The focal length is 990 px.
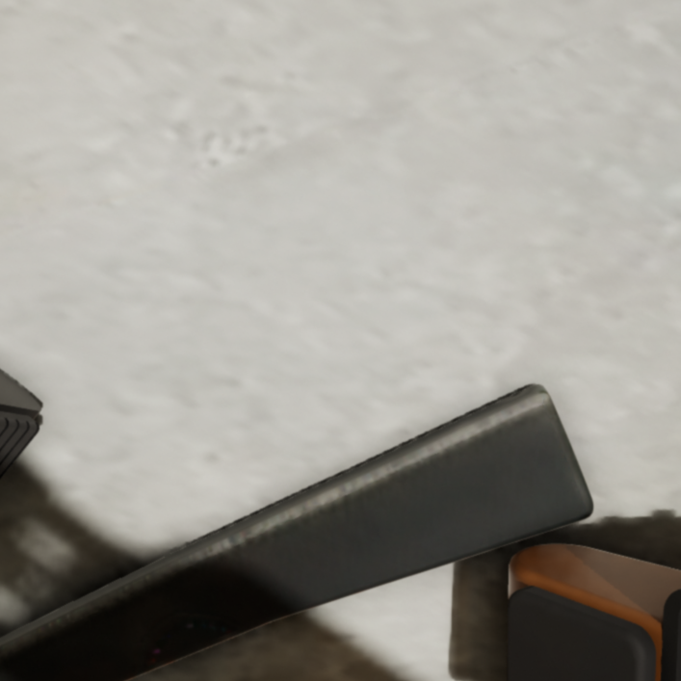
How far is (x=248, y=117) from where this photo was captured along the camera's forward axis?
5.35 inches

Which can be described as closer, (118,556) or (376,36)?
(376,36)

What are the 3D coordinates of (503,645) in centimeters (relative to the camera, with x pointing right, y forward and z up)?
(2.6, 15.9, -4.9)

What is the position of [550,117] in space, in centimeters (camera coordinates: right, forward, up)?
(2.9, 13.6, 3.0)

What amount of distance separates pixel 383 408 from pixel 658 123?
55 mm

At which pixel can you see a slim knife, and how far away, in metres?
(482, 465), 0.143 metres

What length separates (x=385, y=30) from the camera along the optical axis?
13.3 centimetres

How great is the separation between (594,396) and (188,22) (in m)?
0.078

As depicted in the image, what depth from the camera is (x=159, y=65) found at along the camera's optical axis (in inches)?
5.27

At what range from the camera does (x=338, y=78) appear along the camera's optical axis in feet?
0.442

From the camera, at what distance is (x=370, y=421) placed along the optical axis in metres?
0.148

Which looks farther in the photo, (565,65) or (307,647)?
(307,647)

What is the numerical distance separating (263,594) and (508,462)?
4.2 centimetres

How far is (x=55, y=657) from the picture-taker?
5.95 inches

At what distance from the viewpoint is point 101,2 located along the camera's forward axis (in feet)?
0.432

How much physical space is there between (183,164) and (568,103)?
5.3cm

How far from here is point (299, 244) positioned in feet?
0.461
